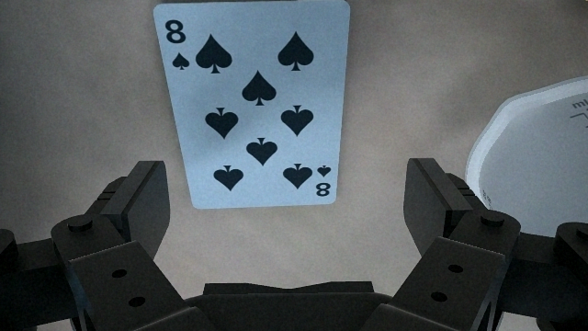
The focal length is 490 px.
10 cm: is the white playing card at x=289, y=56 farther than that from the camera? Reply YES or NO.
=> YES
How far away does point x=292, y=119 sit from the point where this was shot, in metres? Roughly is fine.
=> roughly 0.17 m
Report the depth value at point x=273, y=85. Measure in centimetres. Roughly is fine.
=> roughly 16 cm
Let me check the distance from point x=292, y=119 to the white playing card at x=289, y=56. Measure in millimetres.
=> roughly 25 mm
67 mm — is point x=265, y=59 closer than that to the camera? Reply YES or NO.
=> NO
